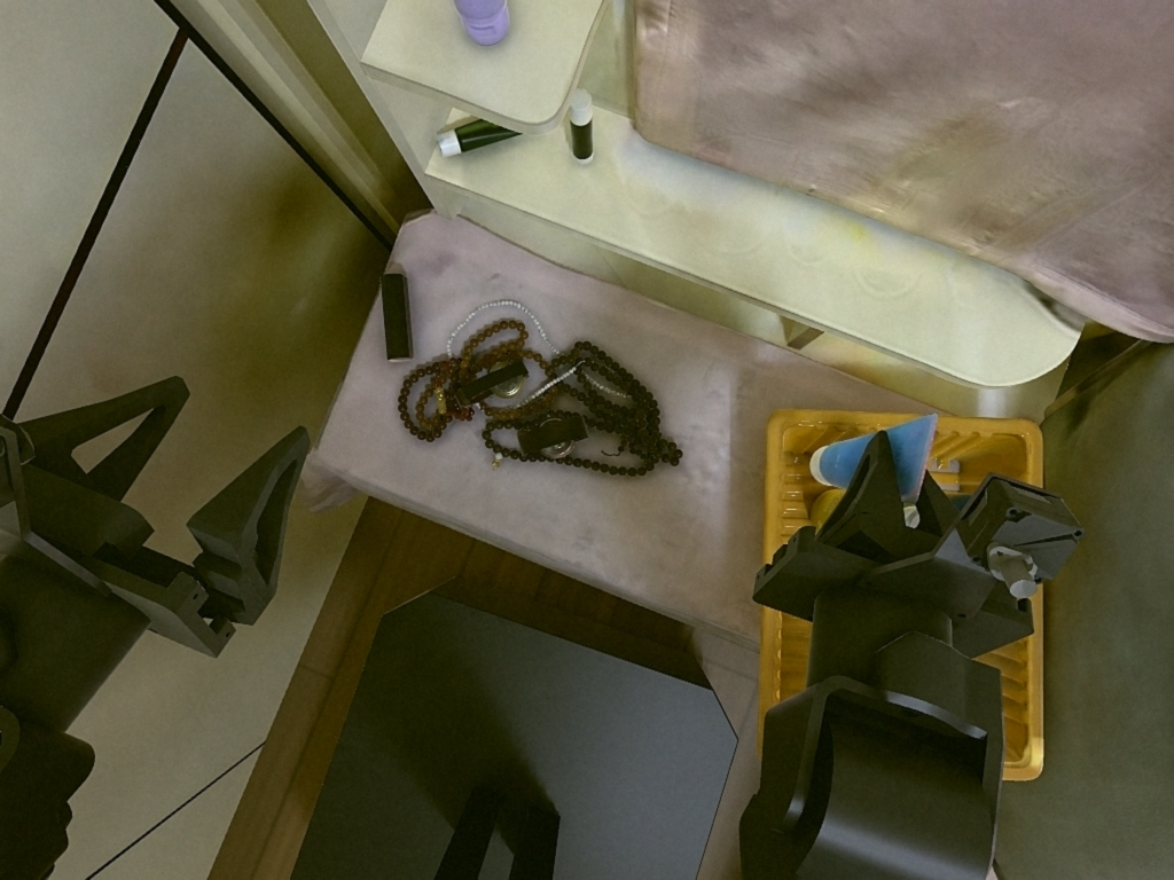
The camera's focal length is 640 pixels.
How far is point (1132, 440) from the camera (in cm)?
45.4
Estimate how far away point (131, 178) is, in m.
0.505
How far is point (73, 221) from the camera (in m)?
0.473
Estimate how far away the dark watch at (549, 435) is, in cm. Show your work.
Physical size: about 5.7 cm
Edge pixels: (517, 435), (585, 437)
Size in the image = sqrt((585 - 517)^2 + (437 - 435)^2) = 68 px
Depth = focal length * physical size / size in the image = 640 * 5.7 / 68 = 53.6 cm
